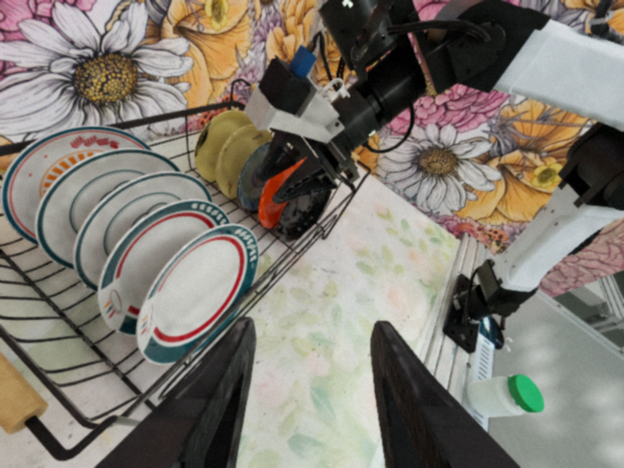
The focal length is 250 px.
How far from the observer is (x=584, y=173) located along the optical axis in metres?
0.31

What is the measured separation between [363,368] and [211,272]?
0.29m

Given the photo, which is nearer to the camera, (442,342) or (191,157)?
(442,342)

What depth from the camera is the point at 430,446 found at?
5.3cm

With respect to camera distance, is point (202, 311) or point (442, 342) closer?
point (202, 311)

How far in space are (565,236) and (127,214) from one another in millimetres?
574

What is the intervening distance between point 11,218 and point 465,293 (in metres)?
0.73

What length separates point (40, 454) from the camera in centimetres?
23.9

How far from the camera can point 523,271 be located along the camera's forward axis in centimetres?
40.9

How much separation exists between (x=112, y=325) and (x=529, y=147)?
0.88m

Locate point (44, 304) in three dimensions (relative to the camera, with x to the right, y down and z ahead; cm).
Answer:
(-33.7, 8.9, 31.0)

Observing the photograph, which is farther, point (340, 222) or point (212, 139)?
point (340, 222)

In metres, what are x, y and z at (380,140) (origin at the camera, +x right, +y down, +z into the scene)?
(0.225, -0.304, 0.804)

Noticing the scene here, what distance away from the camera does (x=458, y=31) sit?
8.03 inches

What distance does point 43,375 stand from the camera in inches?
6.78

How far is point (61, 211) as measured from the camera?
0.27 metres

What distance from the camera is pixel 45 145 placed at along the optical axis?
0.26m
